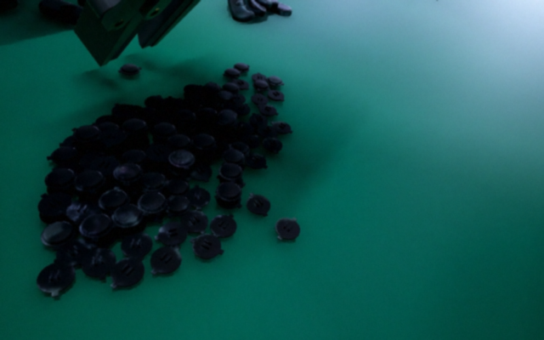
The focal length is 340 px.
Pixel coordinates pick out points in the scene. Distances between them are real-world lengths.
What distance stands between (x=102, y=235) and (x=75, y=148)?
5.7cm

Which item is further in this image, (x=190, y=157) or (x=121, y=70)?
(x=121, y=70)

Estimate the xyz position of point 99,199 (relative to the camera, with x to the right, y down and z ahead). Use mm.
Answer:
(-69, 12, 135)

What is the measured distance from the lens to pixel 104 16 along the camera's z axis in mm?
131

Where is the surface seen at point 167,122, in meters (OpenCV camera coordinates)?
(-0.052, -0.024, 0.170)

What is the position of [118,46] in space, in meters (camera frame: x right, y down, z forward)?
(-0.081, -0.065, 0.178)

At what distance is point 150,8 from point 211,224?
0.312 ft

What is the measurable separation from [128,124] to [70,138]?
3.0 cm

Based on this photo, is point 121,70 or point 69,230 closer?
point 69,230

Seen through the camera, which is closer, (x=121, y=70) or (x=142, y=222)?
(x=142, y=222)

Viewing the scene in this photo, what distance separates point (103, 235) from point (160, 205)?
0.92 inches

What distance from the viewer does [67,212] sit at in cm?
13.0

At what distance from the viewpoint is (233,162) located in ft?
0.54

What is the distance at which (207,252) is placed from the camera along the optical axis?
135 millimetres

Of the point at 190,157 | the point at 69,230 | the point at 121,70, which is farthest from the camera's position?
the point at 121,70

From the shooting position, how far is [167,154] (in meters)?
0.15

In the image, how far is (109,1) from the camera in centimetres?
12.9

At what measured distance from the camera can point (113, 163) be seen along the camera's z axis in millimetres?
145

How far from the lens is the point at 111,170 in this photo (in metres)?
0.14

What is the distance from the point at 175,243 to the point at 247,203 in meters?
0.04

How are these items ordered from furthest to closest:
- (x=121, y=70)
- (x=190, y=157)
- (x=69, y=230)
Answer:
(x=121, y=70) → (x=190, y=157) → (x=69, y=230)

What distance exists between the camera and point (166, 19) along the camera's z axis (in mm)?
191
